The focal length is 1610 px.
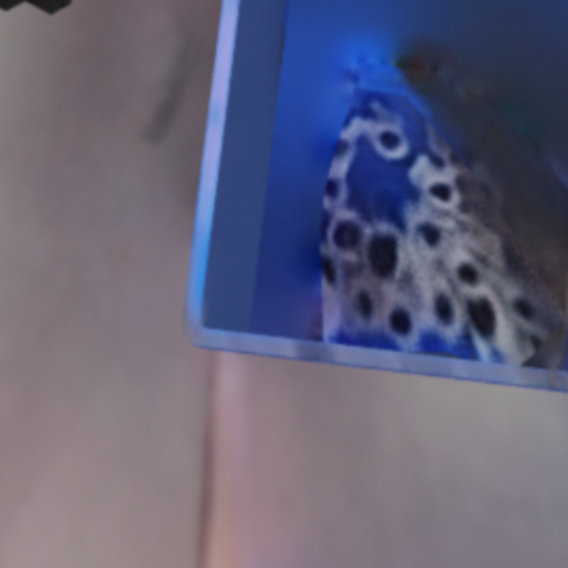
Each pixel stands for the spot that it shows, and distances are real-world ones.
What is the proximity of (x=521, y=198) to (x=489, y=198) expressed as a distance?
0.117ft

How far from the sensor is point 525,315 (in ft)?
5.769

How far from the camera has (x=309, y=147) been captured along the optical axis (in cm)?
182.6

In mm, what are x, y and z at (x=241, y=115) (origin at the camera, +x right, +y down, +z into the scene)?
(-43, -171, 1627)

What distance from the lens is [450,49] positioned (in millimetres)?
1833

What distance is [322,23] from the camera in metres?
1.848

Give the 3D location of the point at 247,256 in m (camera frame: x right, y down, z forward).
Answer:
(-0.040, -0.030, 1.741)

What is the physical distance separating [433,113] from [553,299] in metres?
0.253

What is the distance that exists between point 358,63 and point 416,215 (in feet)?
0.666

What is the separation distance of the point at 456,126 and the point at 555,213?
149 mm

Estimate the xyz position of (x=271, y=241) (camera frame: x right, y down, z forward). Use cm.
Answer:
(-1.4, -4.8, 181.3)

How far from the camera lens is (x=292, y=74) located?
1841 millimetres

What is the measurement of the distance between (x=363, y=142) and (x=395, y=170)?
0.048 metres

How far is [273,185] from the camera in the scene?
5.980 ft

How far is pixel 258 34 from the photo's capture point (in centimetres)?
167.7

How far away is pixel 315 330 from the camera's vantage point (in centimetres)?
179.4

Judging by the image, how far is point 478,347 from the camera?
176.0 cm
